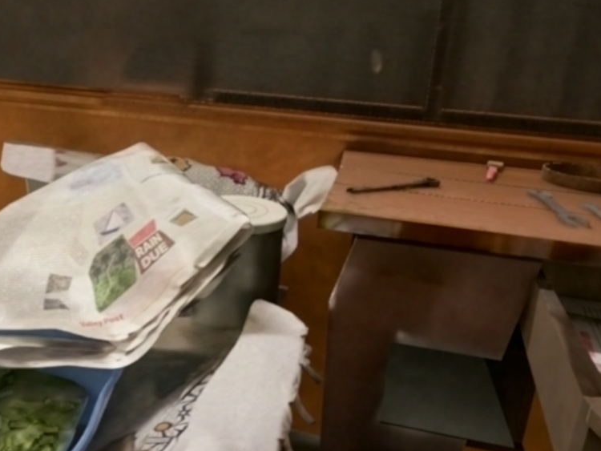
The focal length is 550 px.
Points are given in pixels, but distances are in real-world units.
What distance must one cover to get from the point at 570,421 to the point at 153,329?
0.489m

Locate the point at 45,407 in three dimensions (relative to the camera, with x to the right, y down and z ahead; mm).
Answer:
(-331, 234, 681)

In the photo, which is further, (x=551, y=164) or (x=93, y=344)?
(x=551, y=164)

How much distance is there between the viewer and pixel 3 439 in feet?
2.047

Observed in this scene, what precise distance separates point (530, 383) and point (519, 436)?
8.6 centimetres

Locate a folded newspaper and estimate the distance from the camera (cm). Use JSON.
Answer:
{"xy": [122, 290], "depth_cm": 79.3}

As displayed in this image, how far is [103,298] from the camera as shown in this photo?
2.604 ft

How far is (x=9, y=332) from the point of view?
2.526ft

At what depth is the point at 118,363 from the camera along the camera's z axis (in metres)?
0.699

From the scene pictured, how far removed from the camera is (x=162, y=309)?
2.468 ft

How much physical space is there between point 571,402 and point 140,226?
61.9 centimetres

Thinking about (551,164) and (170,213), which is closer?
(170,213)

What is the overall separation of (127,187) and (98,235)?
4.56 inches

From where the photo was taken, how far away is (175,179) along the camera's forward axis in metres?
0.959

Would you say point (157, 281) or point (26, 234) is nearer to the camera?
point (157, 281)

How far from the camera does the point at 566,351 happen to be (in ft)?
1.792

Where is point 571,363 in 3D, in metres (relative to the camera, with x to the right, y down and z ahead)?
(0.237, 0.122, 0.526)

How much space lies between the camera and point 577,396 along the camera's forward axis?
49.2cm
